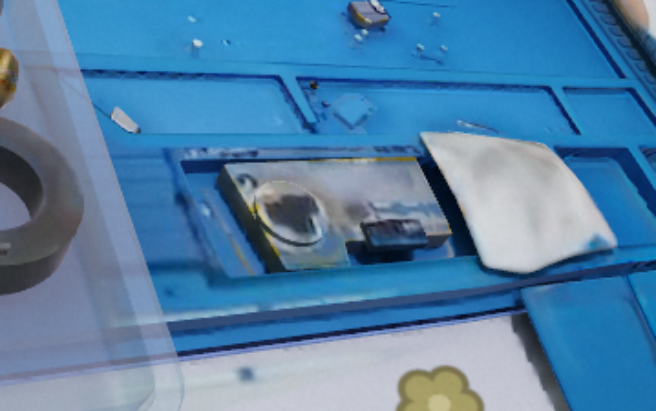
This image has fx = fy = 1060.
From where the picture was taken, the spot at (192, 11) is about 12 inches away.
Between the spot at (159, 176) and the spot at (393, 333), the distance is 3 inches.
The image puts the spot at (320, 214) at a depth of 10 inches.
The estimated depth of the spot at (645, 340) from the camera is 11 inches.
